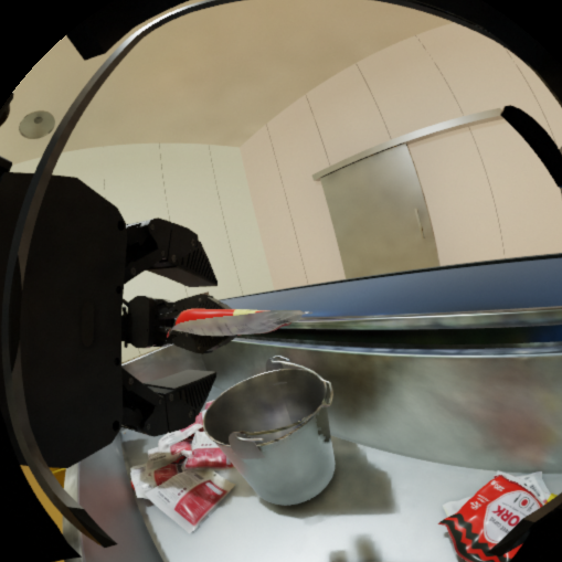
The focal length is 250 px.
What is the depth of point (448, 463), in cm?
32.1
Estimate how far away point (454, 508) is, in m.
0.229
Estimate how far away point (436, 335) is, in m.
0.343
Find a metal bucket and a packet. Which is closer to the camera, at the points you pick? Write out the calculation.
Metal bucket: pixel (253, 427), depth ~ 48.4 cm
Packet: pixel (212, 326), depth ~ 24.9 cm
Comparison: 24.9 < 48.4
Answer: packet
